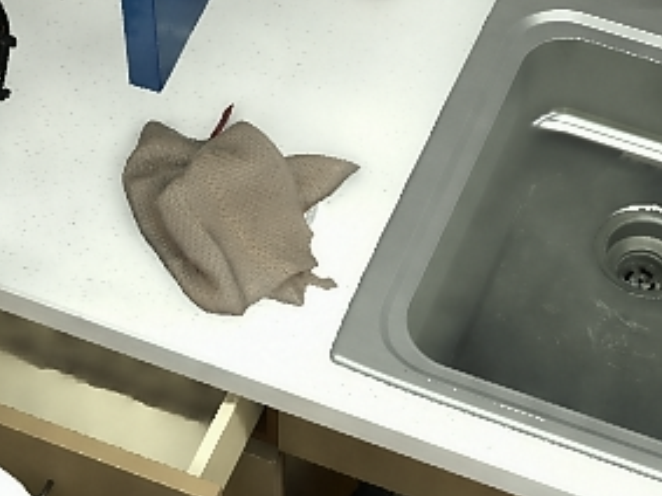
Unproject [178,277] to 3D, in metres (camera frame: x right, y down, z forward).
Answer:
(-0.137, 0.026, 1.623)

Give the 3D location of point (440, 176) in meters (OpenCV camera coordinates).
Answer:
(0.103, -0.066, 1.703)

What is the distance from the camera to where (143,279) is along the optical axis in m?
1.632

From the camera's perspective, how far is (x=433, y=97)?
1.768 meters

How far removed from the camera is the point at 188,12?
1022 mm

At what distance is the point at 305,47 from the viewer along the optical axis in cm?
180.2

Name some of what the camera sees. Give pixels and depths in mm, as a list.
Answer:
- brown towel [200, 225]: 1601 mm

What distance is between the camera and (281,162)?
1644mm

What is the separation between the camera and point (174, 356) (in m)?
1.596

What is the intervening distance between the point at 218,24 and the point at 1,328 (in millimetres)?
373

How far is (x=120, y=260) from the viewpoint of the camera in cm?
164.4

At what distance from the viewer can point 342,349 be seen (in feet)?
5.204

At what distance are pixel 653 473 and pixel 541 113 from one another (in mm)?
503
